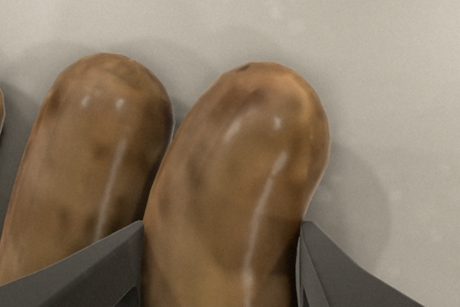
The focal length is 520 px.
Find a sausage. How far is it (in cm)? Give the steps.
Location: (239, 149)
Opposite edges: (141, 252), (296, 262)
Span in pixels = √((296 - 141)² + (262 - 252)²) = 155 px
Physical span ≈ 3.1 cm
Distance = focal length × physical span / span in pixels = 520 × 3.1 / 155 = 10.4 cm
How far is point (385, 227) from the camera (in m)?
0.142
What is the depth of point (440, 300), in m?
0.139
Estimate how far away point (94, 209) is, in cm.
11.4
